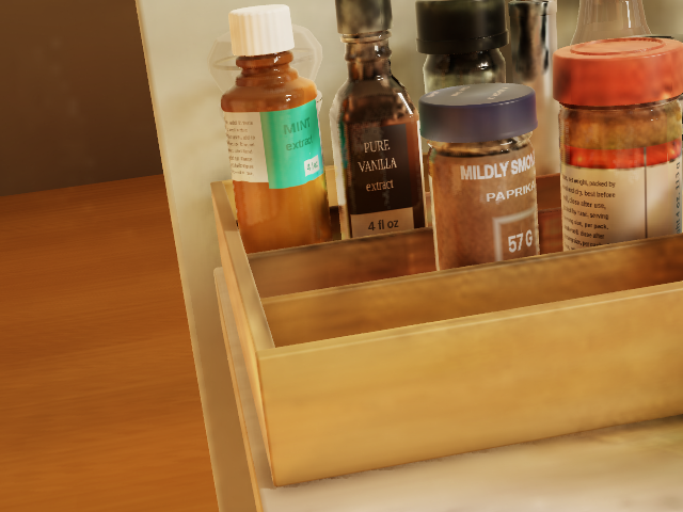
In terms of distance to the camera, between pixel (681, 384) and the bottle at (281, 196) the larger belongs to the bottle at (281, 196).
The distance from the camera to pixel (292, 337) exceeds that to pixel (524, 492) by 7.3 centimetres.
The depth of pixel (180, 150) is 62.8 centimetres.
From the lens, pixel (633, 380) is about 40.6 centimetres away.
